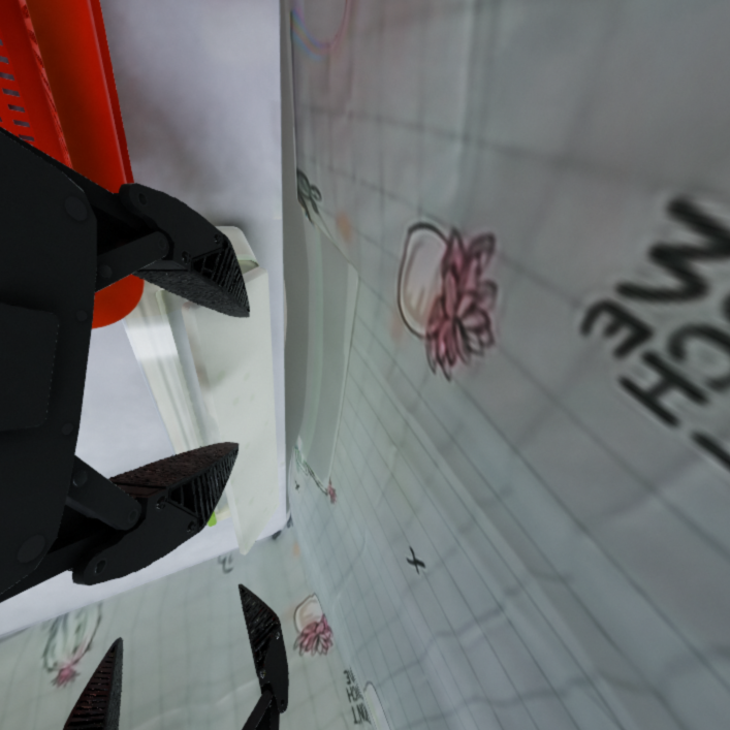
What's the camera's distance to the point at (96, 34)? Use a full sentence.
In this image, the depth of the point at (96, 34) is roughly 0.110 m.
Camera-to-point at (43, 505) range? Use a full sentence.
The camera sees the point at (43, 505) at a depth of 0.058 m.
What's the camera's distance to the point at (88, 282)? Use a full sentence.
Seen from the camera, the point at (88, 282) lies at a depth of 0.064 m.
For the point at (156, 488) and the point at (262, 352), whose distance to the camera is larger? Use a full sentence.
Between the point at (156, 488) and the point at (262, 352), the object deeper in the scene is the point at (262, 352).
